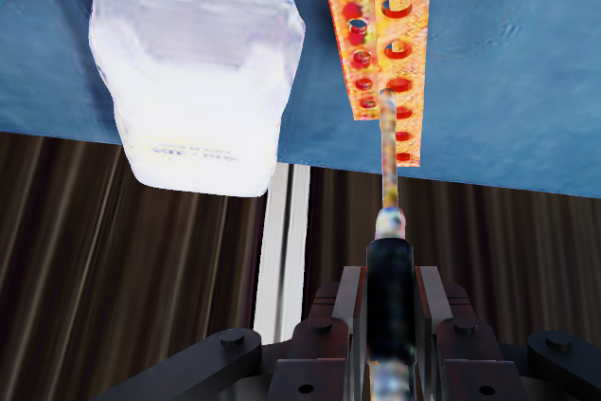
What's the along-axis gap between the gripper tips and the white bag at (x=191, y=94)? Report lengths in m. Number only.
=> 0.171
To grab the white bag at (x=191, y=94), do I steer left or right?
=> left
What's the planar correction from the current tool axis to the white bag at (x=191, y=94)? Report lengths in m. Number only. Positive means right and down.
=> (-0.120, -0.057)
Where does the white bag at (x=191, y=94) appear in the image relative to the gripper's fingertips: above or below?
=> above
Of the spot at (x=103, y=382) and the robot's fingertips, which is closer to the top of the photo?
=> the robot's fingertips
